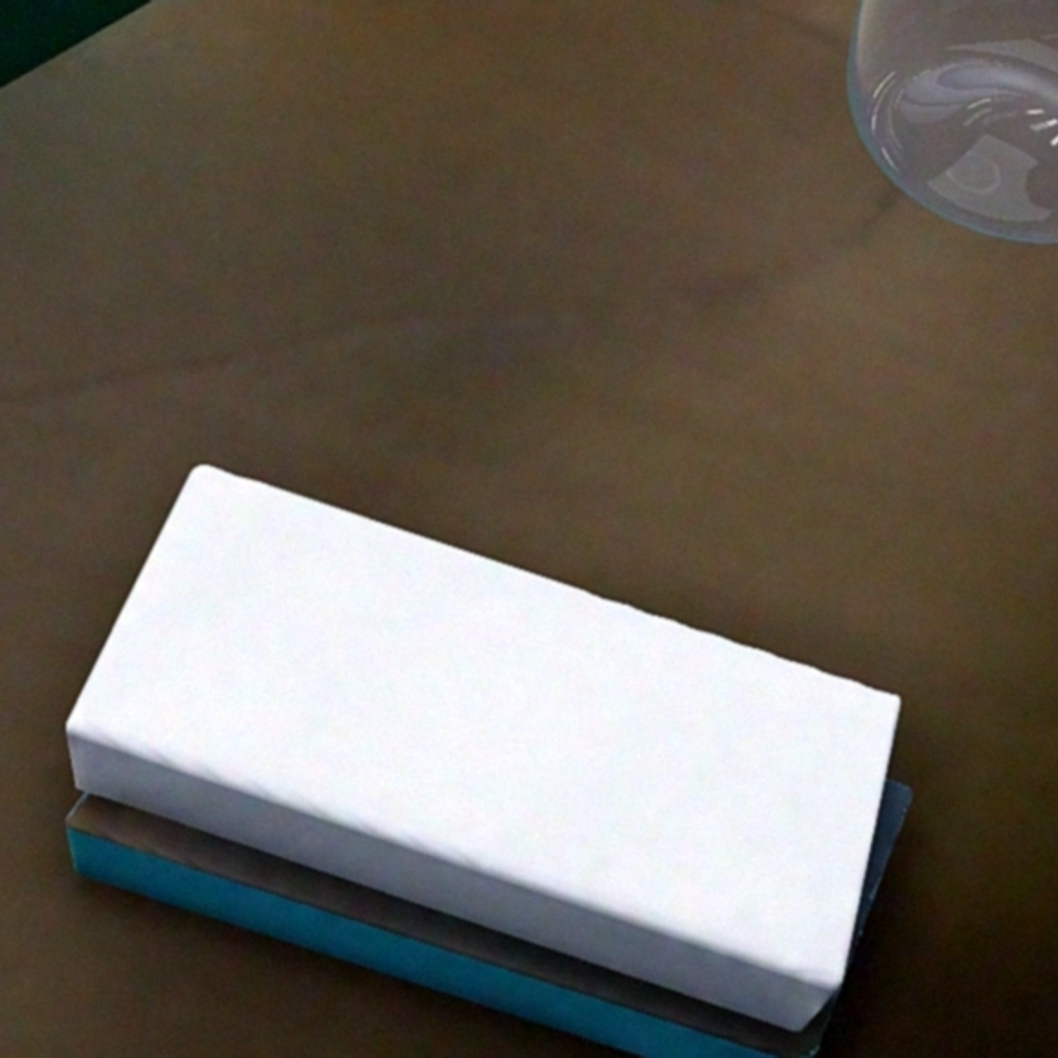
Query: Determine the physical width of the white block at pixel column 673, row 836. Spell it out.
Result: Forty-eight millimetres
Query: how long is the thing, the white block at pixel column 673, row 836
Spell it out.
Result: One hundred four millimetres
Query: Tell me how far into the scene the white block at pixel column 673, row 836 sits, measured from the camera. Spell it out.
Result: Two hundred twenty-seven millimetres
